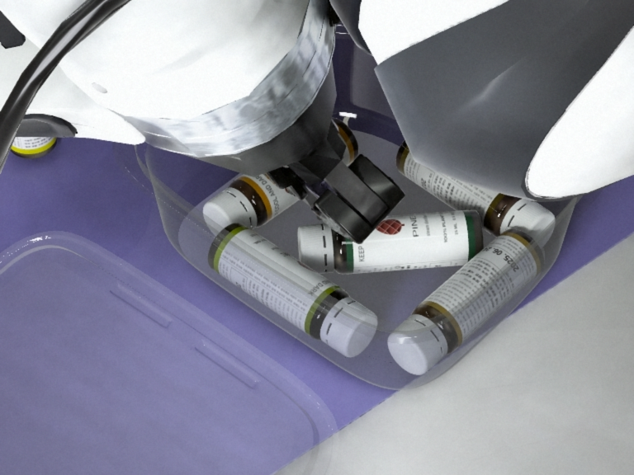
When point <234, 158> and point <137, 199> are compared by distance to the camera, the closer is point <234, 158>.
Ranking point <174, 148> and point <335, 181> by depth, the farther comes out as point <335, 181>.
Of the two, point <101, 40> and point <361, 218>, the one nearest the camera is point <101, 40>.
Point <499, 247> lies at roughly 641 millimetres from the camera.
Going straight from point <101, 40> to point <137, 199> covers 311 millimetres.
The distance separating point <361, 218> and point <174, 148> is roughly 104 millimetres.
